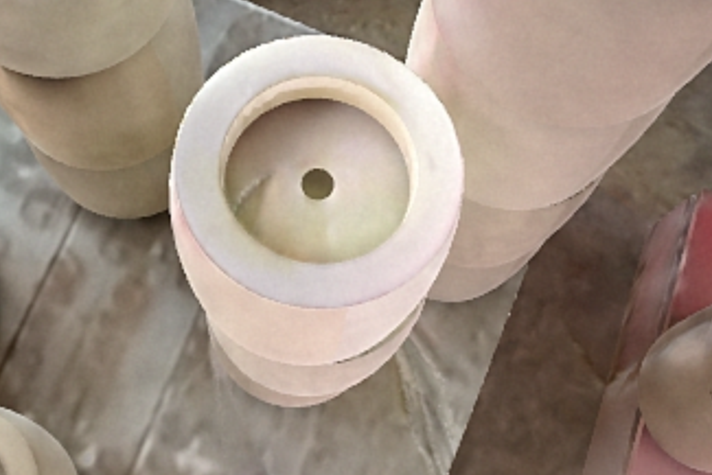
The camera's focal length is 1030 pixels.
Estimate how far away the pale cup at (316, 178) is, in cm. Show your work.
Real span: about 15.9 cm
Edges: (286, 362), (340, 37)
Span in pixels = sqrt((340 - 286)^2 + (362 - 37)^2) = 329 px
Distance = focal length * real span / span in pixels = 1030 * 15.9 / 329 = 49.8 cm
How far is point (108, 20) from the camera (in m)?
0.514
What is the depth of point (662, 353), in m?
0.792
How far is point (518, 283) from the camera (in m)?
0.851
